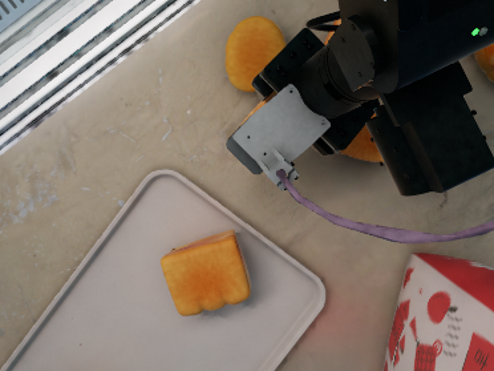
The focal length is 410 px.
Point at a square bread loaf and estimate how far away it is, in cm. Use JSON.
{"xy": [202, 267], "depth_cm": 44.3}
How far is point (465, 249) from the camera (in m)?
0.507
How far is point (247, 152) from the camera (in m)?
0.350
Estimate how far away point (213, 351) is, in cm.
50.3
